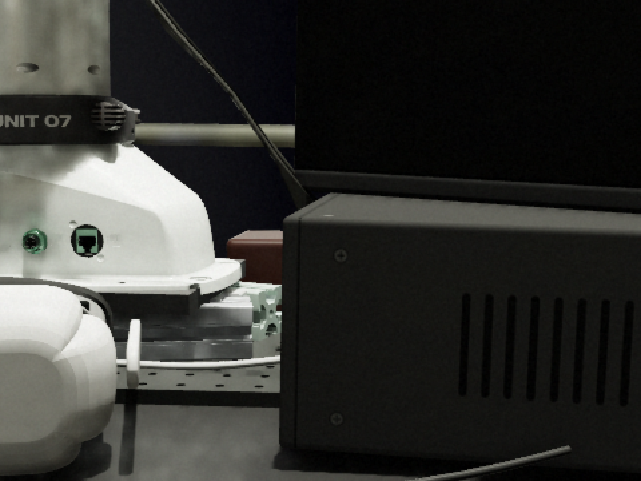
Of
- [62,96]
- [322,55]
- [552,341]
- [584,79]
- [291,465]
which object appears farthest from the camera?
[62,96]

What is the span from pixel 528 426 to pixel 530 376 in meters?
0.026

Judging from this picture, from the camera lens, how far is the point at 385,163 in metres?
0.627

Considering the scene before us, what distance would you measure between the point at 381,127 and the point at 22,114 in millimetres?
260

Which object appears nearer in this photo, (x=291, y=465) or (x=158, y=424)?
(x=291, y=465)

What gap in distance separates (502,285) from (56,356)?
0.722 feet

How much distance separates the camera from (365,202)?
588mm

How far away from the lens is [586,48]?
553 mm

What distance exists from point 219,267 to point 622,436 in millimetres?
364

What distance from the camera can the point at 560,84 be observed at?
563 millimetres

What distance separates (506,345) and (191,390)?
22.5 cm

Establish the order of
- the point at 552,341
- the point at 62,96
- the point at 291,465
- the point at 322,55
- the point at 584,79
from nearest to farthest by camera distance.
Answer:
the point at 552,341 → the point at 291,465 → the point at 584,79 → the point at 322,55 → the point at 62,96

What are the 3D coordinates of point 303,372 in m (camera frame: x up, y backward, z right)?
(-0.067, -0.500, -0.008)

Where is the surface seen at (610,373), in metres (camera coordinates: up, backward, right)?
(-0.064, -0.478, 0.140)

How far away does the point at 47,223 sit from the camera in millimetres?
698

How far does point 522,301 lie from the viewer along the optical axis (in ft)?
1.574

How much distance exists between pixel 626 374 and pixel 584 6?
0.209m

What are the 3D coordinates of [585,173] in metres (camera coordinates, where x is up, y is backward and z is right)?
(0.038, -0.560, 0.150)

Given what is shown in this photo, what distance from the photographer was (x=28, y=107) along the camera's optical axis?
69.7 centimetres

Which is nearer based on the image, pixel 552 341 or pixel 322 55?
pixel 552 341

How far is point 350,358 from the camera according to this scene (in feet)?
1.626

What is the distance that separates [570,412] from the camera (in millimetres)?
483

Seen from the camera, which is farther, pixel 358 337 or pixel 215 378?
pixel 215 378
